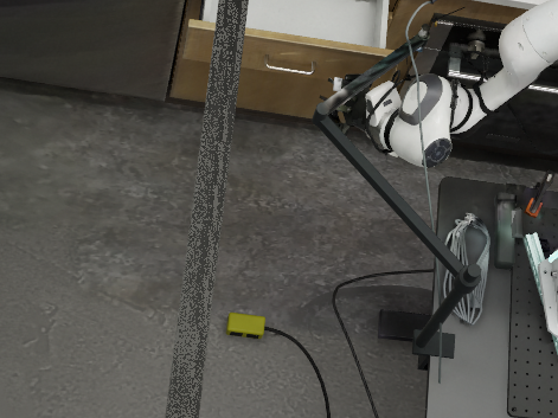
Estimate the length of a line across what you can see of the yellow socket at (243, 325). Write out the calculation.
Actual size ≈ 9.2 cm
Edges: (226, 323), (264, 328)
Size in the image = √((264 − 226)² + (328 − 323)²) = 38 px
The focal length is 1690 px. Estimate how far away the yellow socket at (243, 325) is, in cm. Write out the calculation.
Distance from the camera = focal length × actual size / size in the image = 1690 × 9.2 / 38 = 409.2 cm
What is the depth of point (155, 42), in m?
3.893
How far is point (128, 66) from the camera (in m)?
4.031
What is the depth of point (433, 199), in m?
4.363
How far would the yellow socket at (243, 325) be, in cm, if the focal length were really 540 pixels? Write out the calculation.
Distance from the camera = focal length × actual size / size in the image = 540 × 9.2 / 38 = 130.7 cm
